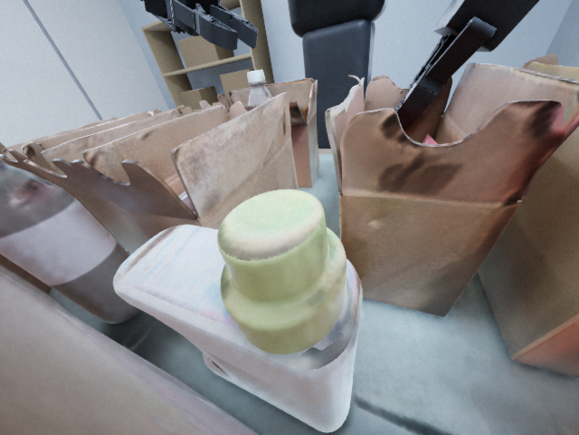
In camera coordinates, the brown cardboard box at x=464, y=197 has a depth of 12.5 cm.
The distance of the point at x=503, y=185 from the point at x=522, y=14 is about 19.4 cm.
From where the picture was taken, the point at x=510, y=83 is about 14.4 cm away.
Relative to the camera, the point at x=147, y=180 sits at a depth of 13.6 cm.
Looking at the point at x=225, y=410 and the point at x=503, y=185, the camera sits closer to the point at x=503, y=185.
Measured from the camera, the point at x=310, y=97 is 33.7 cm away.
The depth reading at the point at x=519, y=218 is 17.7 cm.
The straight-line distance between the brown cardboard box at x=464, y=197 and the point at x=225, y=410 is 25.0 cm.
